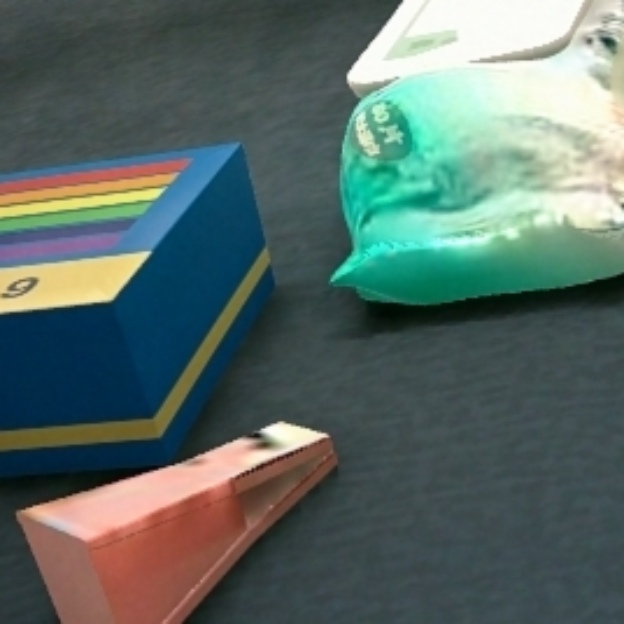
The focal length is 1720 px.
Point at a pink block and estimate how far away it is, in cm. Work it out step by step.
Pixel: (150, 546)
Endpoints: (169, 466), (211, 589)
Span in the image = √((211 - 169)² + (589 - 466)²) = 130 px
Real span ≈ 3.1 cm
Depth = focal length · real span / span in the image = 1720 · 3.1 / 130 = 41.0 cm
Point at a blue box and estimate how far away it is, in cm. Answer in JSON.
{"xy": [124, 329], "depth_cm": 43.4}
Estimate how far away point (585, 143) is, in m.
0.474
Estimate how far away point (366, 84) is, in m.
0.510
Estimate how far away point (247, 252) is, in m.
0.512
